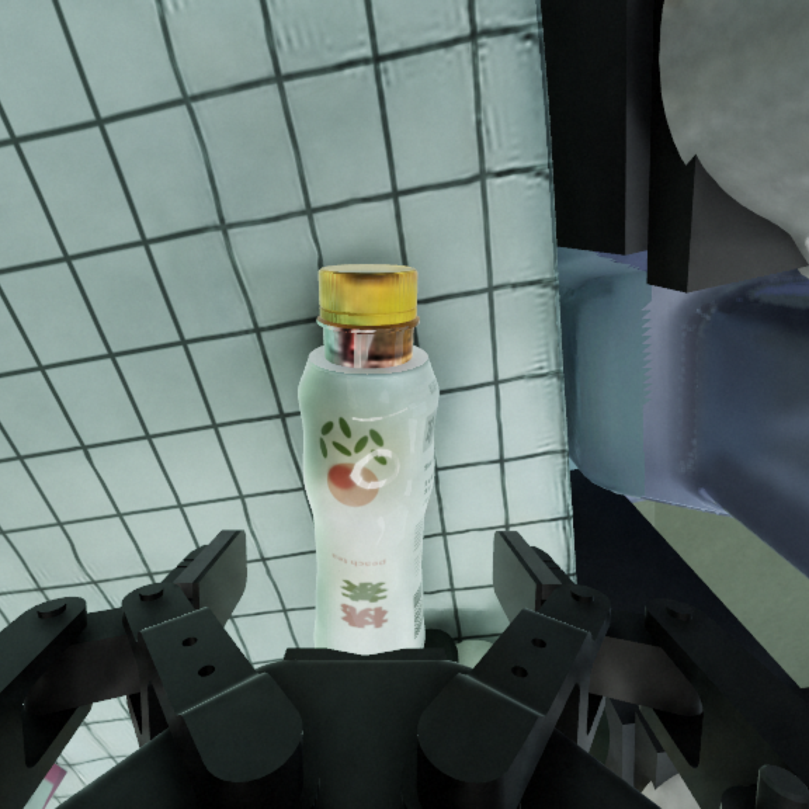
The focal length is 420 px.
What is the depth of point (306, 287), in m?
0.189
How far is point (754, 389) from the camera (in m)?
0.301
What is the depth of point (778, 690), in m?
0.069
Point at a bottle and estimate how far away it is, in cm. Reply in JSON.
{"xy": [370, 433], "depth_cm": 15.5}
